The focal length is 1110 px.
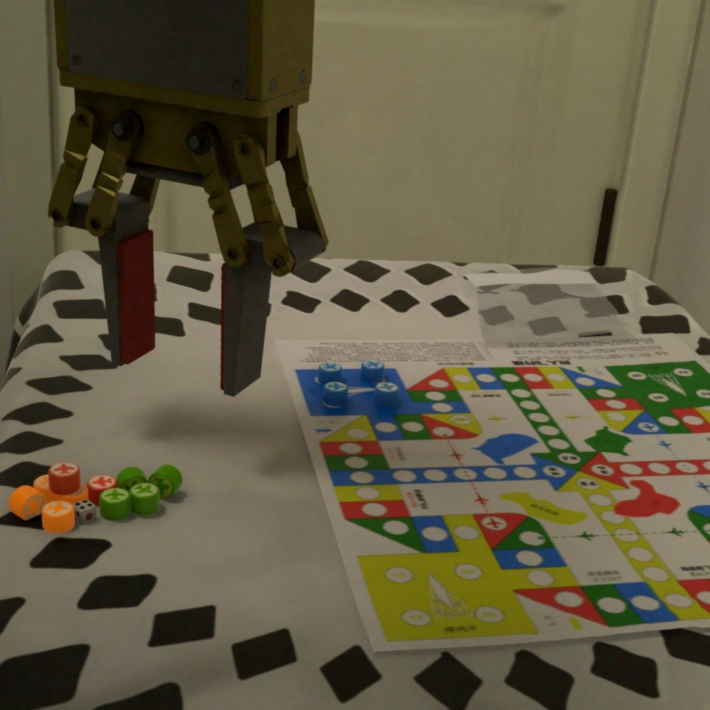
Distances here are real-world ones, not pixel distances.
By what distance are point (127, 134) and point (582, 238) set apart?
128.7 cm

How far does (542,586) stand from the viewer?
1.358ft

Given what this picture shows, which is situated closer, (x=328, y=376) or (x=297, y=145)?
(x=297, y=145)

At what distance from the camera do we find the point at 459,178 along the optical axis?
5.156ft

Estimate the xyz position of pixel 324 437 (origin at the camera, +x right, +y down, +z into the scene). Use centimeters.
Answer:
(-1.4, 3.8, 51.1)

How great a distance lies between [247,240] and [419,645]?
0.17 metres

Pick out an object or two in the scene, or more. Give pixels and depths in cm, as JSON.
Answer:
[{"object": "clear plastic packaging", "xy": [562, 317], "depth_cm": 66.9}, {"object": "white paper strip", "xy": [566, 277], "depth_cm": 72.1}]

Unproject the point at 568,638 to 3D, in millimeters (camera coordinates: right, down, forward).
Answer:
(74, 98, 383)

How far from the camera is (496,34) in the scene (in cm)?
149.8

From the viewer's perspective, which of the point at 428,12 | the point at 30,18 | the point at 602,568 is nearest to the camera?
the point at 602,568

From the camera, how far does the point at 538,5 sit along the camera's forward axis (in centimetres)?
149.7

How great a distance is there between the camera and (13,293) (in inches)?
59.13

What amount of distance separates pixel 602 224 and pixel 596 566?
1.25 m

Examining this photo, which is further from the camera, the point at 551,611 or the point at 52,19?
the point at 52,19

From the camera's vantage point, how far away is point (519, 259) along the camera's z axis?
1.65m

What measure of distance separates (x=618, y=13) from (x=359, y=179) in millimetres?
420

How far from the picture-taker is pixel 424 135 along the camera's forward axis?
1.54 m

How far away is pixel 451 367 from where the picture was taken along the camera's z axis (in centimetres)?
59.7
